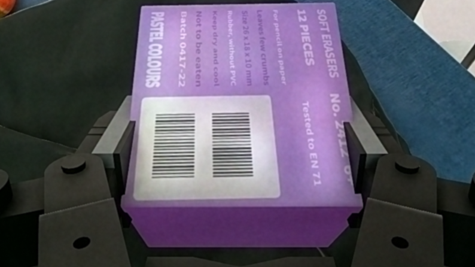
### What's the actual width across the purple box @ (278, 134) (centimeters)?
5.6 cm

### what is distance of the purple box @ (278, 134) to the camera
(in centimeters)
11.0 cm

